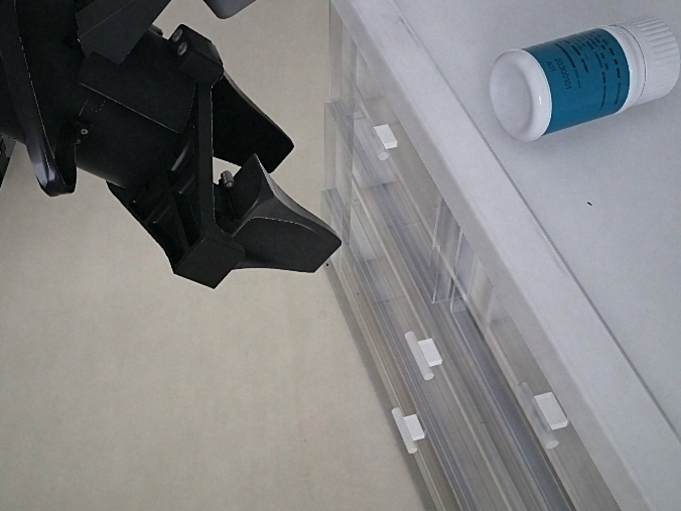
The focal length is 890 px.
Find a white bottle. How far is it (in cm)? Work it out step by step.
Location: (549, 69)
Edge pixels: (490, 104), (642, 57)
Apparent span = sqrt((642 - 490)^2 + (104 - 57)^2) = 159 px
True span: about 6.2 cm
Depth = focal length * true span / apparent span = 890 * 6.2 / 159 = 34.7 cm
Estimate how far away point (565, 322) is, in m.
0.310
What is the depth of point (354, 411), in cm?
56.5
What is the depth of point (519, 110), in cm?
36.5
